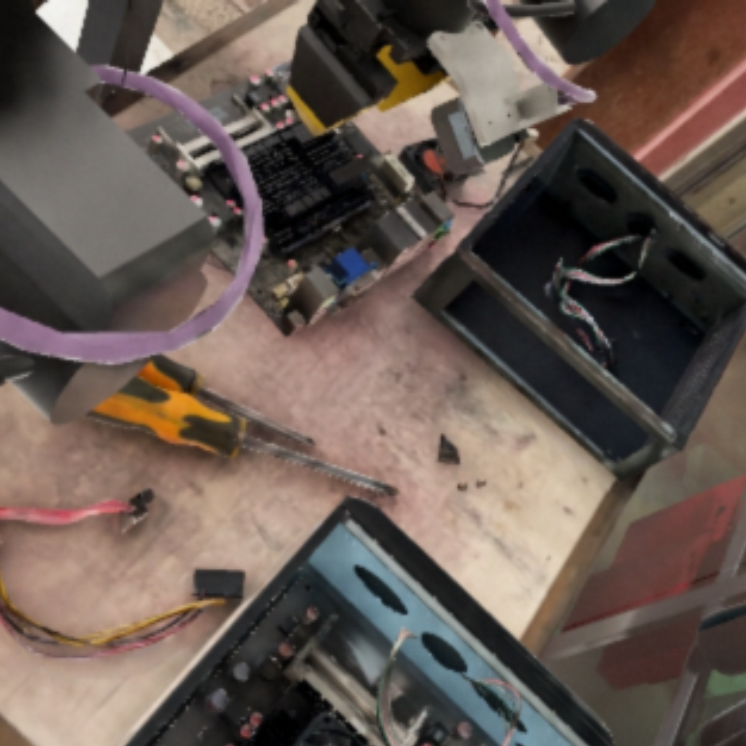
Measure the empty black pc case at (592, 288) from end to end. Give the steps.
Real span ≈ 18.9 cm
Edges: (495, 203), (712, 394)
Apparent span = √((712 − 495)² + (394 − 203)²) = 289 px
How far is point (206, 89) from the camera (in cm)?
69.6
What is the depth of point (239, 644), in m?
0.516
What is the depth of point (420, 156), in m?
0.735
